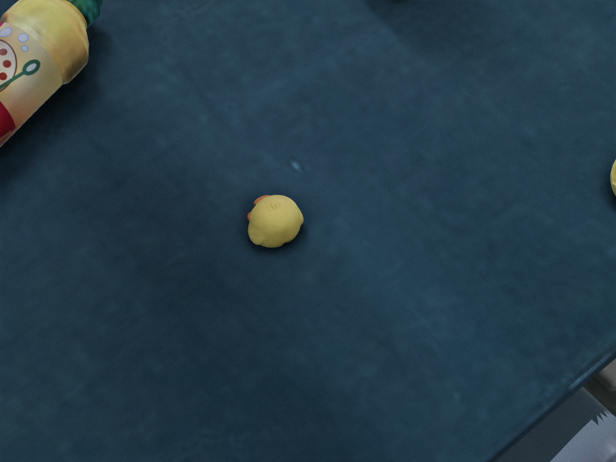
Operator: Give the depth of the point at x=556, y=134 relative to the camera.
a) 29.2 inches
b) 47.9 inches
c) 78.6 inches
Robot: a)
Operator: Figure out whether the point at x=544, y=50 or the point at x=127, y=331 is nearer the camera.
a) the point at x=544, y=50
b) the point at x=127, y=331
Robot: b)
Operator: what depth is the point at x=412, y=104 at
a) 62.6 inches
b) 29.6 inches
Robot: b)
Operator: Estimate how far from the lens the point at x=337, y=340 is.
a) 43.3 inches
b) 26.1 inches
Robot: b)
Operator: Would you say the point at x=403, y=62 sits under 10 inches away from the camera?
a) No
b) Yes
Robot: a)
Operator: Depth reading at the point at x=227, y=55?
a) 5.5 inches
b) 30.4 inches
c) 9.8 inches
d) 17.2 inches
Robot: b)
